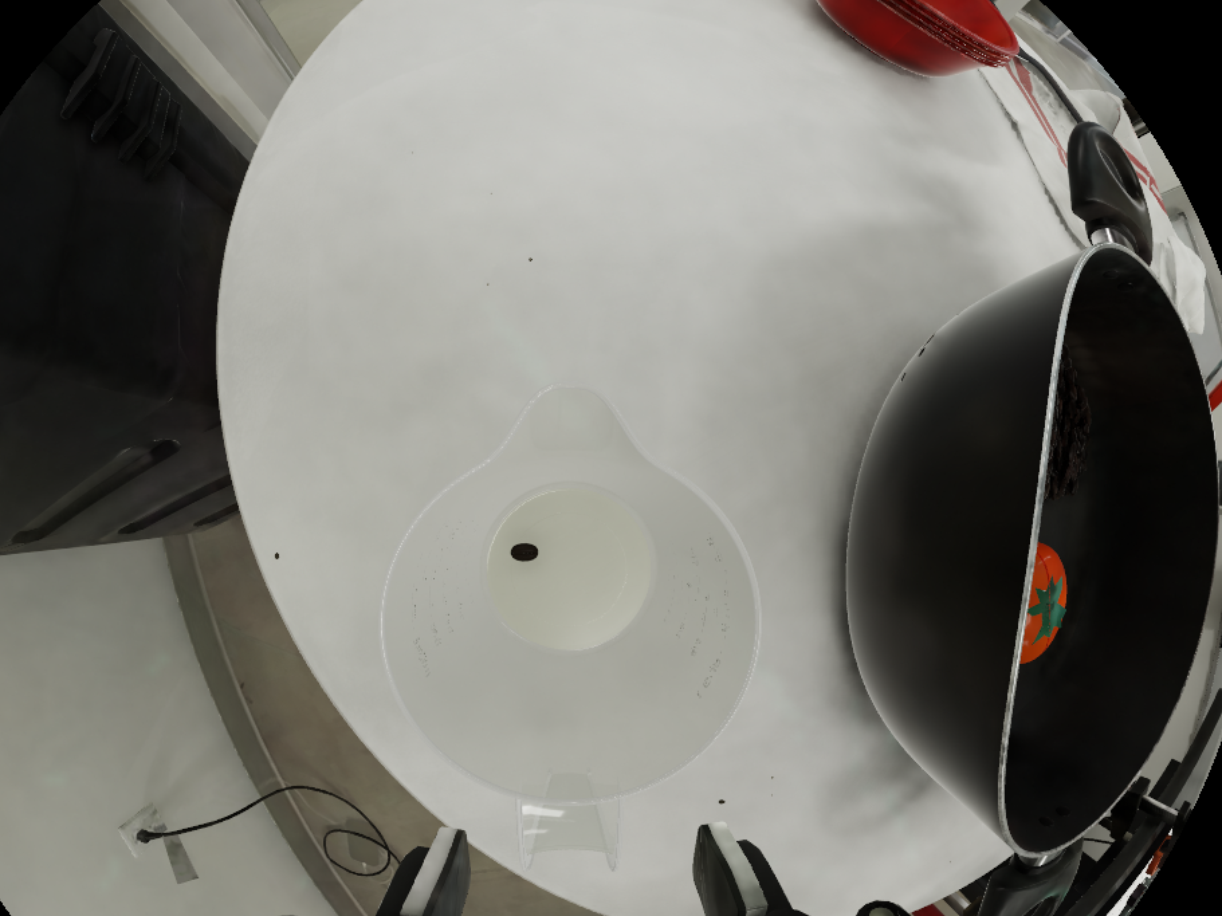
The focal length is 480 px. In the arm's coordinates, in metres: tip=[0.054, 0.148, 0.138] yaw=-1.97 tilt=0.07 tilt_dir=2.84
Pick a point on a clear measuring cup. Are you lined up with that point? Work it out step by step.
Clear measuring cup: at (631, 577)
Going straight down, the gripper lands at: (576, 722)
Offset right in the picture ≈ 0.021 m
Offset up in the picture ≈ 0.062 m
Picture right, in the arm's axes = (cos(yaw), sin(yaw)) = (cos(-1.97), sin(-1.97)) = (-0.389, -0.921)
Picture up, in the arm's axes = (-sin(yaw), cos(yaw)) = (0.921, -0.389)
Move = offset right × picture right + offset up × picture up = 0.021 × (-0.389, -0.921) + 0.062 × (0.921, -0.389) = (0.049, -0.043) m
Goal = tip + move = (0.054, 0.148) + (0.049, -0.043) = (0.103, 0.105) m
Length of the move = √(0.049² + (-0.043)²) = 0.065 m
Lined up (within 0.02 m)? 0.065 ≥ 0.02, so no
